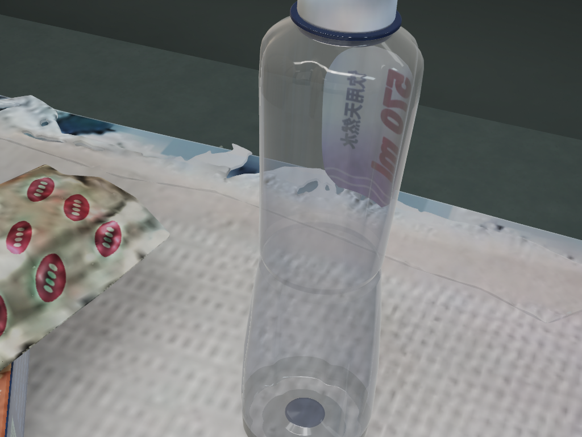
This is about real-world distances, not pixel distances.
(1) How far is it from the spot at pixel x=104, y=223 over to the spot at pixel x=49, y=237? Use a full sentence.
Solution: The segment joining the spot at pixel x=104, y=223 and the spot at pixel x=49, y=237 has a length of 38 millimetres.
(2) How far is it from the spot at pixel x=10, y=236 over to the clear plastic bottle @ x=339, y=198? Use a full sentence.
Solution: The segment joining the spot at pixel x=10, y=236 and the clear plastic bottle @ x=339, y=198 has a length of 183 millimetres.
(3) How far is it from the spot at pixel x=17, y=285 over to the spot at pixel x=16, y=249? Use a full sentence.
Solution: The segment joining the spot at pixel x=17, y=285 and the spot at pixel x=16, y=249 has a length of 18 millimetres.
(4) How far is it from the spot at pixel x=26, y=259 over to the spot at pixel x=107, y=223? Use a full sentence.
Solution: The segment joining the spot at pixel x=26, y=259 and the spot at pixel x=107, y=223 has a length of 55 millimetres.
(5) What's the range from the camera to the clear plastic bottle @ x=339, y=198? Use a full sentence.
Solution: The depth of the clear plastic bottle @ x=339, y=198 is 327 millimetres.
(6) Depth to the spot at pixel x=107, y=223, please. Use a full sentence.
Solution: In camera coordinates, the spot at pixel x=107, y=223 has a depth of 461 millimetres.
(7) Work out how far the spot at pixel x=17, y=285 is from the camera's viewpoint. Use a full sentence.
Solution: From the look of it, the spot at pixel x=17, y=285 is 410 millimetres from the camera.
(8) depth of the spot at pixel x=49, y=237
Use a full sentence.
Solution: From the look of it, the spot at pixel x=49, y=237 is 429 millimetres from the camera.
